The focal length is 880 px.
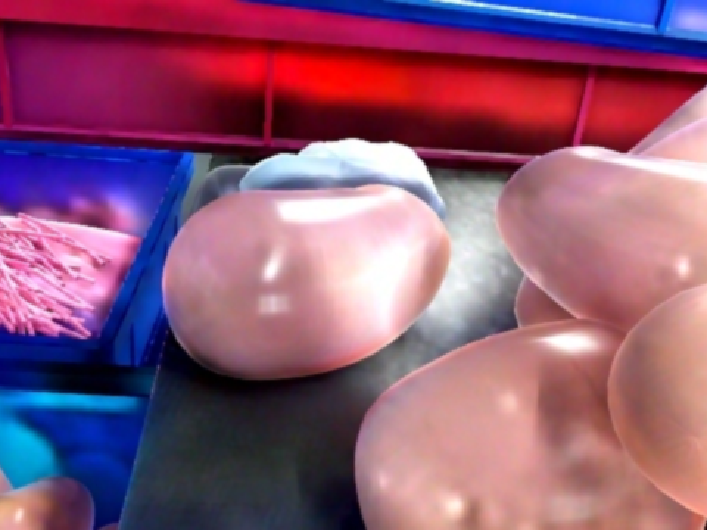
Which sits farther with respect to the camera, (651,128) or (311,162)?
(651,128)

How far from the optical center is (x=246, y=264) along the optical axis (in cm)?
29.5

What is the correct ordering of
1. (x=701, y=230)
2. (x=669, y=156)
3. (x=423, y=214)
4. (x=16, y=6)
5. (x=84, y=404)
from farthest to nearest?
(x=84, y=404) → (x=16, y=6) → (x=423, y=214) → (x=669, y=156) → (x=701, y=230)

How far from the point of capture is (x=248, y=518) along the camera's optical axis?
0.893 feet

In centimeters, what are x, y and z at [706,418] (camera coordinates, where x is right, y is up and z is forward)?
(7.1, -3.1, 17.7)

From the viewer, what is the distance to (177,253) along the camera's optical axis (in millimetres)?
310

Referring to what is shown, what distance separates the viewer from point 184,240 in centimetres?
30.9

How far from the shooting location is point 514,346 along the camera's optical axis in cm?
24.4

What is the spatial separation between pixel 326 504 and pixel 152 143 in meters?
0.298

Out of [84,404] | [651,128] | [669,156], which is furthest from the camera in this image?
[84,404]

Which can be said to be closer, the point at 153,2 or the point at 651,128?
the point at 153,2

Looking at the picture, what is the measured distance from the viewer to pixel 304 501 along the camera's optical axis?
281 mm

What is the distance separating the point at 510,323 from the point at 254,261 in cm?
14.2

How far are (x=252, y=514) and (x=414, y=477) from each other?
0.068m

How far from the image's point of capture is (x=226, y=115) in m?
0.503

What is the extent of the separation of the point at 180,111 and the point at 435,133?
0.147 metres

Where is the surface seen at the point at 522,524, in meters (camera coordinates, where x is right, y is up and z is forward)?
(0.042, -0.066, 0.222)

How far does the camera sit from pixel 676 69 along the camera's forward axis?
1.600 feet

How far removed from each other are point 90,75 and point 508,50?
0.230m

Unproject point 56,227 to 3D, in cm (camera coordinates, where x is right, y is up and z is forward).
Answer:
(-34.5, 4.4, 102.7)

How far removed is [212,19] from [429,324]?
0.203 metres

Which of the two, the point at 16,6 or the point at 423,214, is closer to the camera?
the point at 423,214

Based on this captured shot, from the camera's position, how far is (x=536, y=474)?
0.222m
